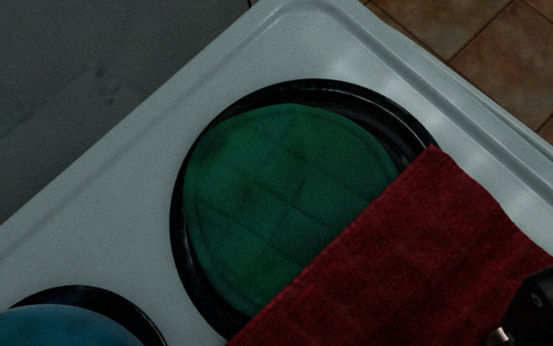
### Looking at this photo, what's the depth of the spot at 50,209 in cm? Format: JSON
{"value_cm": 34.0}

### Please determine how far apart the spot at 493,330 and the spot at 259,269 are. Use cm. Format: JSON
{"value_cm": 17.6}

### What is the depth value of the spot at 493,330 in cm? Format: JSON
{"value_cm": 28.1}

### What depth would a depth sensor at the camera report for the spot at 259,269 in cm? Format: JSON
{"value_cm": 30.0}

### Looking at this photo, what's the depth of the spot at 184,215 in cm? Format: JSON
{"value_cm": 33.0}

### What's the length of the vector from the spot at 532,225 to the spot at 199,156 in cm? Format: JSON
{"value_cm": 27.7}

### For this image, determine the depth of the spot at 424,176. Use cm. Format: JSON
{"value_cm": 30.0}

